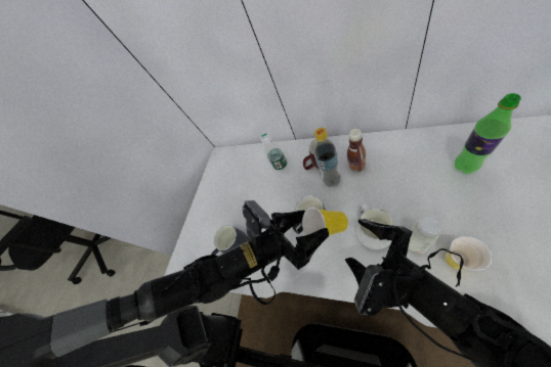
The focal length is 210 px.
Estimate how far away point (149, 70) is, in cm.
69.8
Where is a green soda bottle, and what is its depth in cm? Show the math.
Location: (492, 125)
Edge pixels: (458, 170), (518, 95)
Apparent size = √((518 - 458)² + (170 - 95)²) = 96 px
True size ≈ 22.1 cm
Distance = focal length · true size / apparent size = 210 · 22.1 / 96 = 48.3 cm
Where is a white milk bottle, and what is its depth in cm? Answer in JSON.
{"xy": [419, 241], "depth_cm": 48.5}
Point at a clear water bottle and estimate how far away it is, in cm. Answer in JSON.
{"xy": [270, 150], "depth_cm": 71.5}
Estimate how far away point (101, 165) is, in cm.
62.8
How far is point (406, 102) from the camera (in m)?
0.661
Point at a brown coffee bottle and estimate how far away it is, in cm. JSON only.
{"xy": [357, 153], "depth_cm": 64.4}
